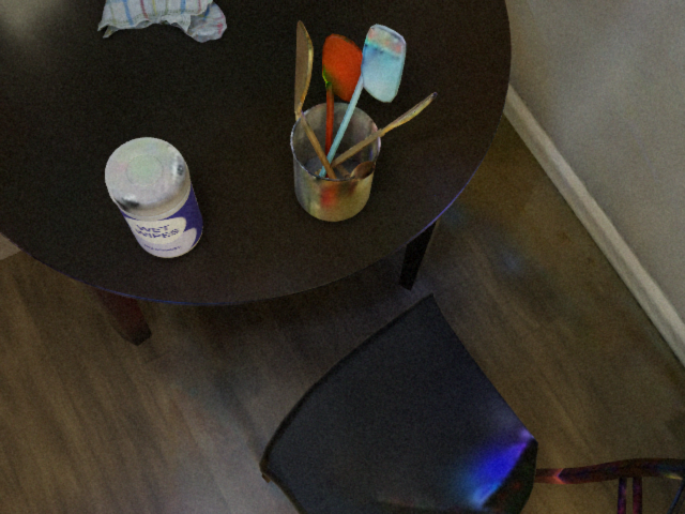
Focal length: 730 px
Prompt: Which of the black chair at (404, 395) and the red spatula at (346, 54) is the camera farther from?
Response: black chair

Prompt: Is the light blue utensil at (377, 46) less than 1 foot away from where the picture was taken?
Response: No

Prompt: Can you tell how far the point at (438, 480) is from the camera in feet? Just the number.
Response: 4.4

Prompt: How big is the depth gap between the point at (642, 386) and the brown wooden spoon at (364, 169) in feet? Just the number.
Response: 2.9

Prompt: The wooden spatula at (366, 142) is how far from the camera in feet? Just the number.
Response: 3.6

